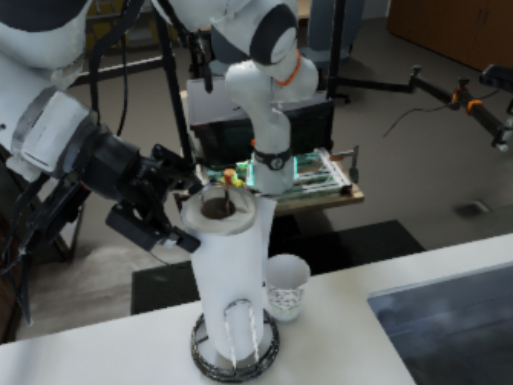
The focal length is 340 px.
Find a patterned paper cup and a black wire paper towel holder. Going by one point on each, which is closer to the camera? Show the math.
Patterned paper cup: at (294, 278), depth ≈ 67.6 cm
Black wire paper towel holder: at (221, 381), depth ≈ 58.9 cm
Depths: 58.9 < 67.6
Closer: black wire paper towel holder
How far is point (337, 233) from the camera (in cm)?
210.8
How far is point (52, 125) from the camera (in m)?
0.304
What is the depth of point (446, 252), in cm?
78.7
